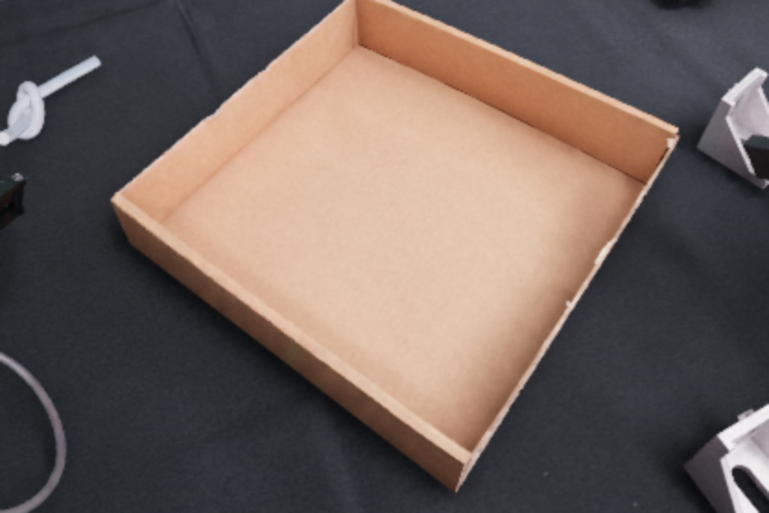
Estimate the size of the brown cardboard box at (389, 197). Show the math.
Actual size: about 20.7 cm
Endpoints: (230, 96), (569, 312)
Size in the image = sqrt((569 - 230)^2 + (312 - 96)^2) = 402 px
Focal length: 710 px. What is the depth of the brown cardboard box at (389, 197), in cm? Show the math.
Depth = focal length * actual size / size in the image = 710 * 20.7 / 402 = 36.6 cm
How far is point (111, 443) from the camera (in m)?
0.308
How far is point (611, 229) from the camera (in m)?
0.365
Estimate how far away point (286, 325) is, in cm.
29.5
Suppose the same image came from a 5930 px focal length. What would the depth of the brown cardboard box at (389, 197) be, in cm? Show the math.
Depth = focal length * actual size / size in the image = 5930 * 20.7 / 402 = 305.4 cm
